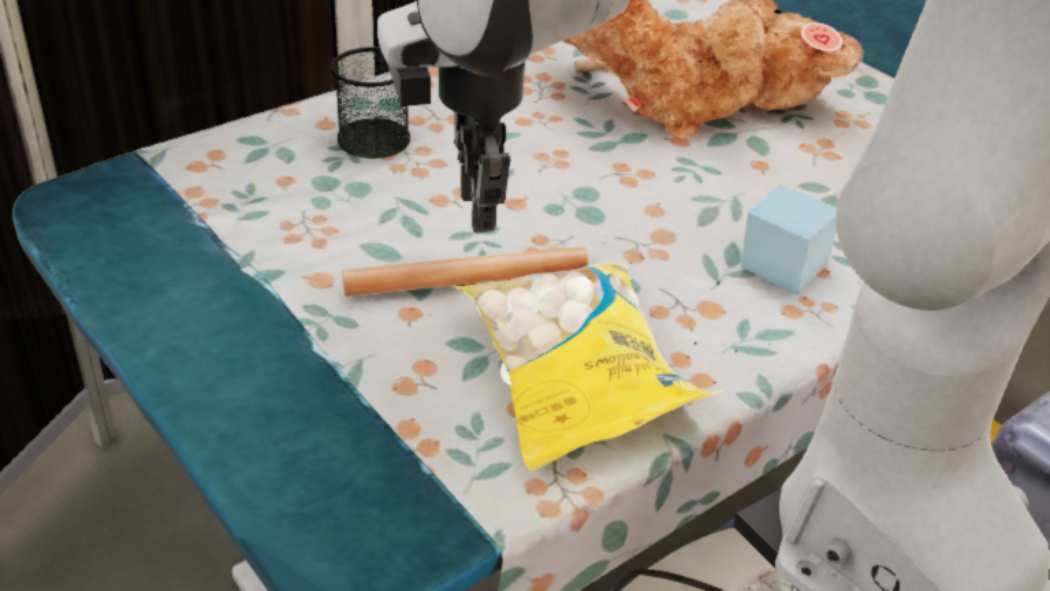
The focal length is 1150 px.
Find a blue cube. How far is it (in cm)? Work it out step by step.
Location: (799, 227)
Edge pixels: (770, 281), (805, 194)
Apparent span = sqrt((805 - 770)^2 + (281 - 194)^2) = 94 px
Actual span ≈ 9.5 cm
Depth = focal length * actual span / apparent span = 1150 * 9.5 / 94 = 116.2 cm
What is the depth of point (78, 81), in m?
1.583
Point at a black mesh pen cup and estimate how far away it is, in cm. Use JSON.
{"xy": [371, 136], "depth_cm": 134.6}
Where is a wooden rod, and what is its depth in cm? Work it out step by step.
Location: (373, 285)
Edge pixels: (343, 283), (587, 257)
Apparent span = sqrt((587 - 343)^2 + (283 - 257)^2) = 245 px
Actual span ≈ 24.1 cm
Depth = focal length * actual span / apparent span = 1150 * 24.1 / 245 = 113.1 cm
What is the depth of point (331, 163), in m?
1.303
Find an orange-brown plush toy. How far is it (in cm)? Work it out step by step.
Location: (730, 74)
Edge pixels: (606, 69), (854, 69)
Apparent span = 854 - 606 = 248 px
Actual span ≈ 29.4 cm
Depth = focal length * actual span / apparent span = 1150 * 29.4 / 248 = 136.3 cm
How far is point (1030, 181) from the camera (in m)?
0.611
